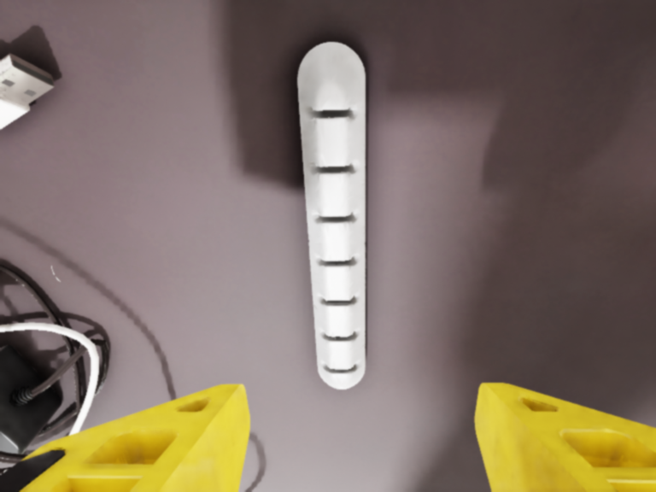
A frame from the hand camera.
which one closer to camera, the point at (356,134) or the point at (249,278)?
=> That's the point at (356,134).
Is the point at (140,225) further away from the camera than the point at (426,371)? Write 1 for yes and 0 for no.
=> 0
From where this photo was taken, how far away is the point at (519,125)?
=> I'd estimate 4.7 inches.
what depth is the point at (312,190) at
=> That's 4.7 inches.
